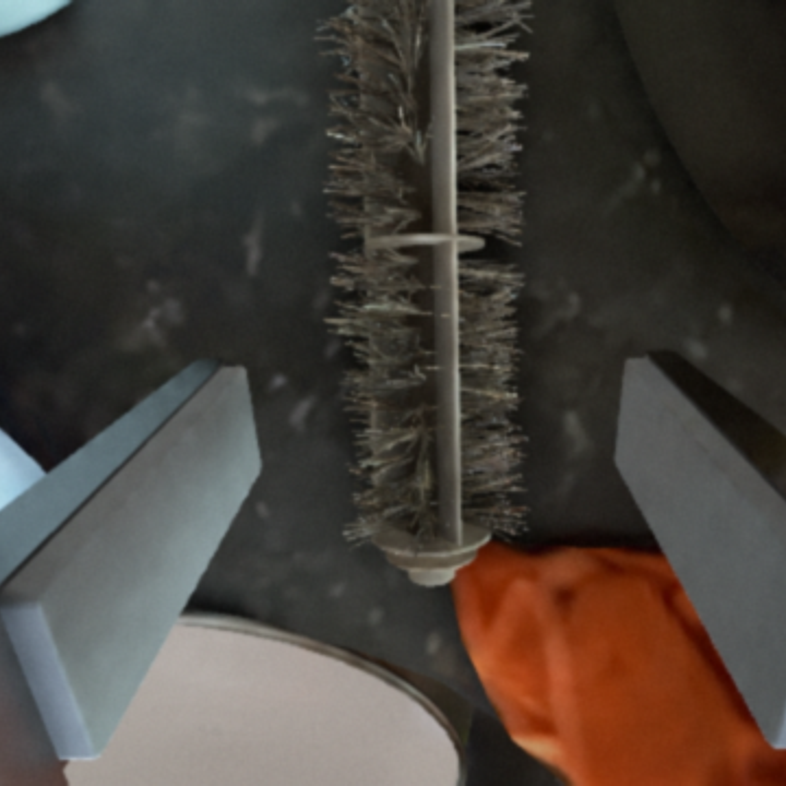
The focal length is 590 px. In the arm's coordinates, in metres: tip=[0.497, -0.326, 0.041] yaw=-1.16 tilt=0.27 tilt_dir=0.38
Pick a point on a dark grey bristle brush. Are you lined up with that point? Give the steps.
Dark grey bristle brush: pixel (429, 549)
Spot straight below the gripper: (437, 378)
Offset right in the image ≈ -0.003 m
Offset up in the image ≈ -0.040 m
Image right, in the arm's axes = (cos(yaw), sin(yaw)) = (cos(-1.16), sin(-1.16)) = (0.399, -0.917)
Image up, in the arm's axes = (-sin(yaw), cos(yaw)) = (0.917, 0.399)
Move = offset right × image right + offset up × image up = -0.003 × (0.399, -0.917) + (-0.040) × (0.917, 0.399) = (-0.038, -0.013) m
New position = tip + move = (0.497, -0.326) + (-0.038, -0.013) = (0.459, -0.339) m
Distance to move = √((-0.038)² + (-0.013)²) = 0.040 m
Lined up (within 0.02 m)? 0.040 ≥ 0.02, so no
